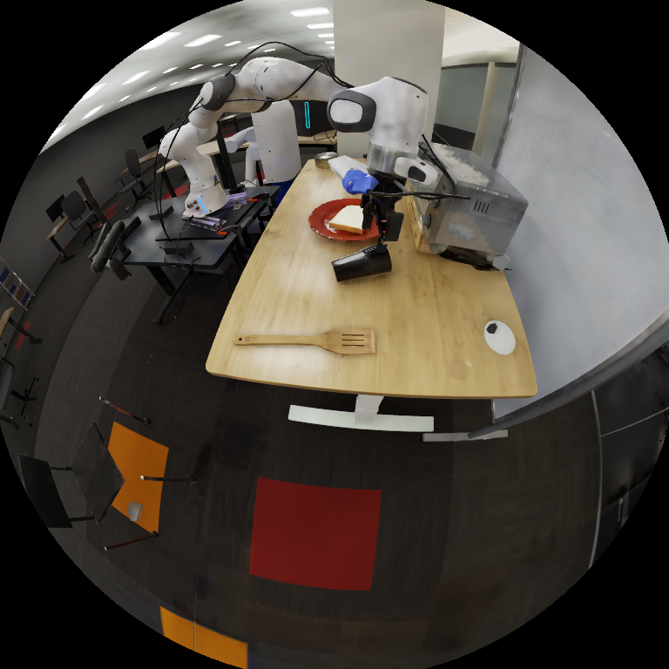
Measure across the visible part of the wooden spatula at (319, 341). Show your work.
Physical size ≈ 29.8 cm
Edges: (233, 341), (374, 341)
Apparent size = 374 - 233 = 141 px
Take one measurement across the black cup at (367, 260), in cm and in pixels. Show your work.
Physical size ≈ 13.2 cm
Edges: (332, 268), (390, 256)
Apparent size = sqrt((390 - 332)^2 + (268 - 256)^2) = 59 px
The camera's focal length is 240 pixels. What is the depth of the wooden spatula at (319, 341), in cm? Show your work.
Depth = focal length * physical size / apparent size = 240 * 29.8 / 141 = 50.7 cm
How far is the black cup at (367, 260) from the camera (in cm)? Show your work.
Depth = focal length * physical size / apparent size = 240 * 13.2 / 59 = 53.7 cm
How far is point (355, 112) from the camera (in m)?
0.266
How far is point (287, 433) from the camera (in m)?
1.127
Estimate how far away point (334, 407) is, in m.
1.192
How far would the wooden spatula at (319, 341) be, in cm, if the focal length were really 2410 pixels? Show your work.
Depth = focal length * physical size / apparent size = 2410 * 29.8 / 141 = 509.3 cm
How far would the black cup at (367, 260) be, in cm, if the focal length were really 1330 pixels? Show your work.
Depth = focal length * physical size / apparent size = 1330 * 13.2 / 59 = 297.6 cm
